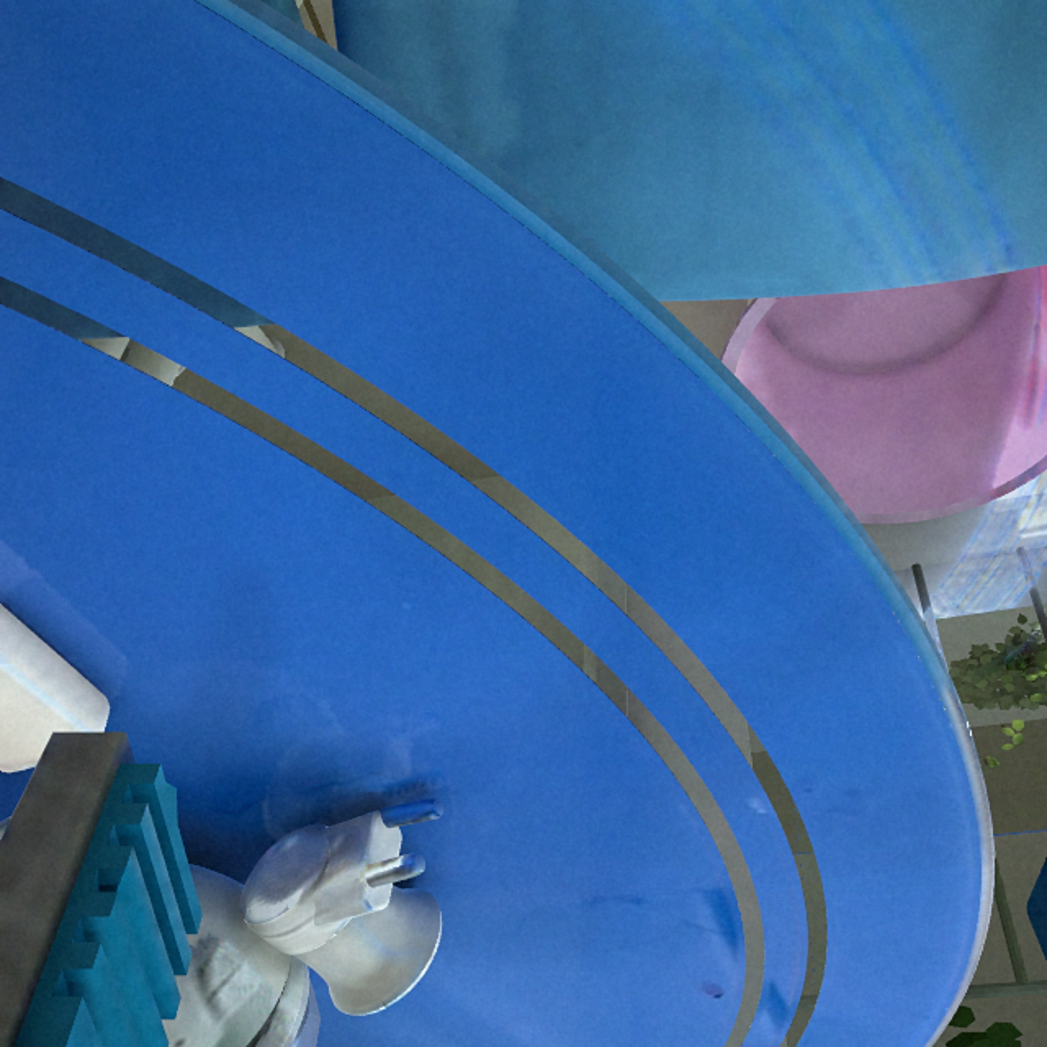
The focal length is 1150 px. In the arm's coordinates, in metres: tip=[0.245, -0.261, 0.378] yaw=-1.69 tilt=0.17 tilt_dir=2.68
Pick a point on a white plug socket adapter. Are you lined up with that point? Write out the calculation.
White plug socket adapter: at (370, 957)
Where the gripper would land: above the image
Gap right in the image ~ -0.060 m
Gap up in the image ~ -0.242 m
Image right, in the arm's axes = (cos(yaw), sin(yaw)) = (cos(-1.69), sin(-1.69)) = (-0.119, -0.993)
Image up, in the arm's axes = (-sin(yaw), cos(yaw)) = (0.993, -0.119)
Move = gap right * image right + gap up * image up = -0.060 * (-0.119, -0.993) + (-0.242) * (0.993, -0.119) = (-0.233, 0.088) m
New position = tip + move = (0.245, -0.261) + (-0.233, 0.088) = (0.012, -0.173) m
Length of the move = sqrt((-0.233)**2 + 0.088**2) = 0.249 m
Lined up (within 0.02 m)? 0.249 >= 0.02, so no
